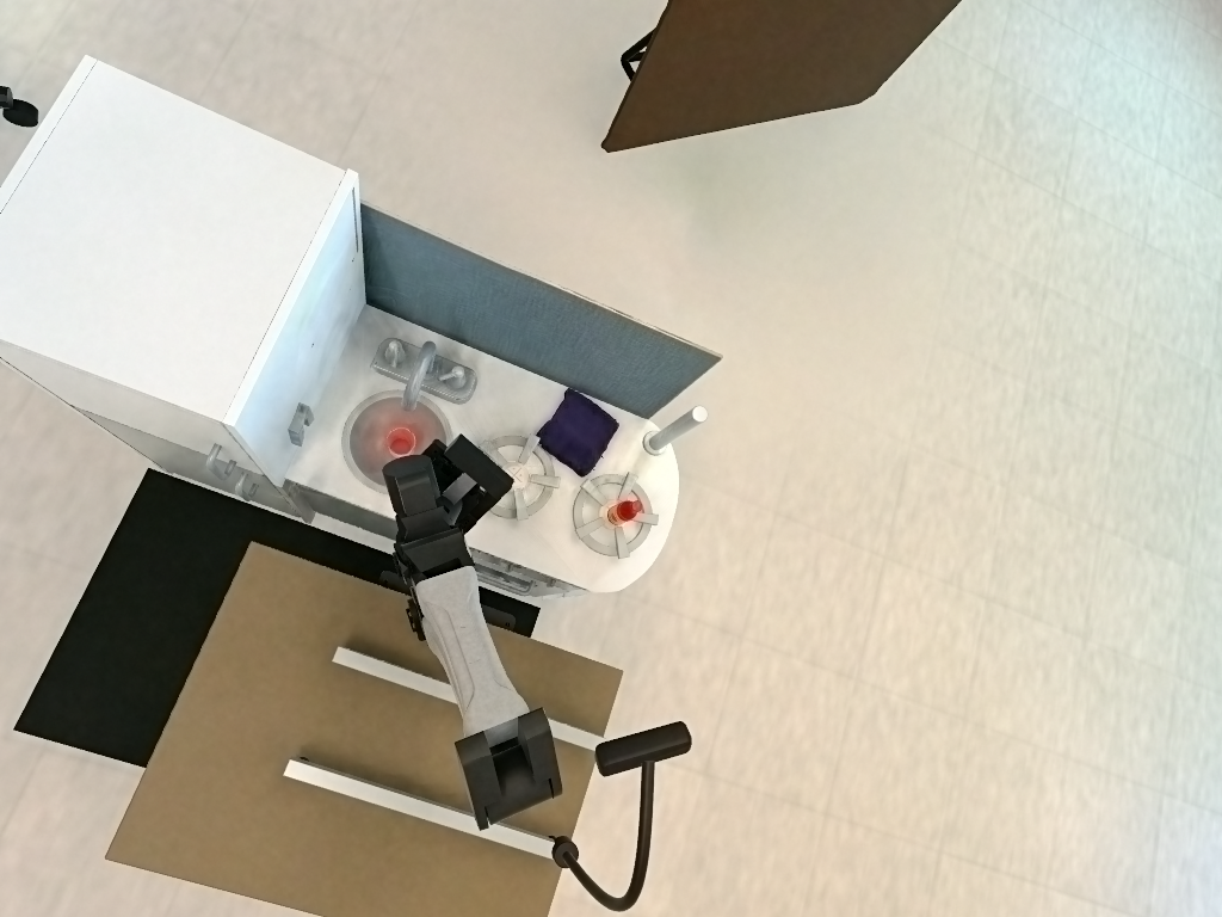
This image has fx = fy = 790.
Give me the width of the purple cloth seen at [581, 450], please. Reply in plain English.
A gripper closing on the purple cloth seen at [581, 450] needs an opening of about 0.10m.
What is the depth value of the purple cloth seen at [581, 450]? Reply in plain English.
The purple cloth seen at [581, 450] appears at a camera distance of 1.26m.
